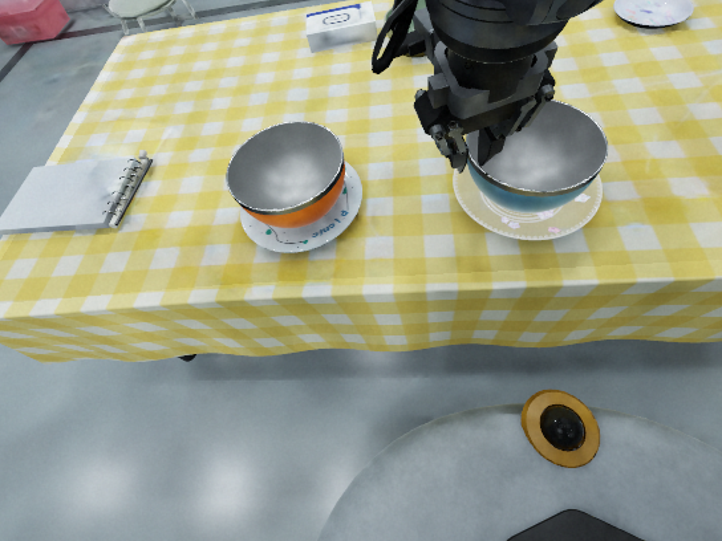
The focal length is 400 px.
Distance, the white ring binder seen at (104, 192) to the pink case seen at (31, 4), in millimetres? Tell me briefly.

Best guess: 1650 mm.

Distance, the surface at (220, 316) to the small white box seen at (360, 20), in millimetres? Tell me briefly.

Best guess: 473 mm.

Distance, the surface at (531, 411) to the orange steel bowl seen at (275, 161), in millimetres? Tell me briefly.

Best guess: 384 mm.

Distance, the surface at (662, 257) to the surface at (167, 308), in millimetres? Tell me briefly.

Best guess: 483 mm.

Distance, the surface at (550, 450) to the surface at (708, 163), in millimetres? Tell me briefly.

Best guess: 330 mm.

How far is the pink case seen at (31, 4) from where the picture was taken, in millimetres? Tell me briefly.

Somewhere near 1418 mm.

